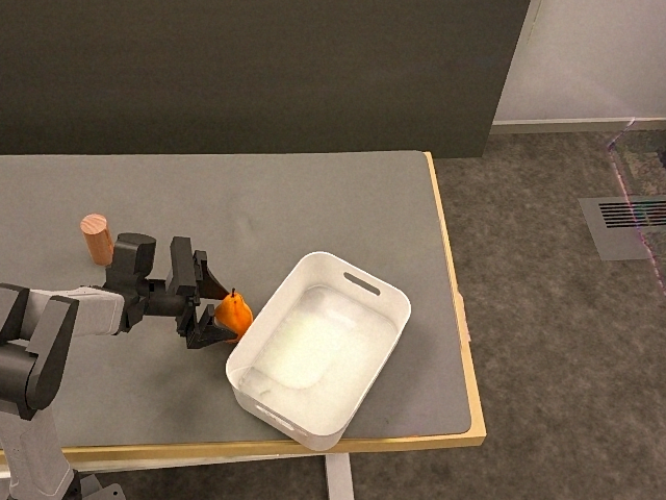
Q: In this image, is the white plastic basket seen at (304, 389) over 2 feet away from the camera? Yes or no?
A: Yes
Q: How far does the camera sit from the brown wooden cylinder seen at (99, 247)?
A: Approx. 4.4 feet
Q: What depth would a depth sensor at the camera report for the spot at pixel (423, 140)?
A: Approx. 8.3 feet
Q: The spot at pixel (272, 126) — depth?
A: Approx. 7.9 feet
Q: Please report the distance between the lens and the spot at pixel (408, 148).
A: Approx. 8.4 feet
